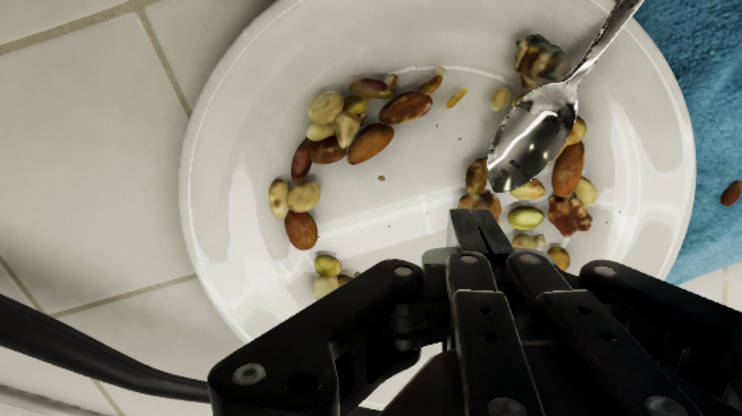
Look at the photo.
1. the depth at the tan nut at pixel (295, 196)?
7.9 inches
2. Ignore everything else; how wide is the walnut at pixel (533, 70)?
0.8 inches
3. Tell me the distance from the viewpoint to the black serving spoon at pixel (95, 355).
8.0 inches
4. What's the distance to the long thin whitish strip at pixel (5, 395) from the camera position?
9.6 inches
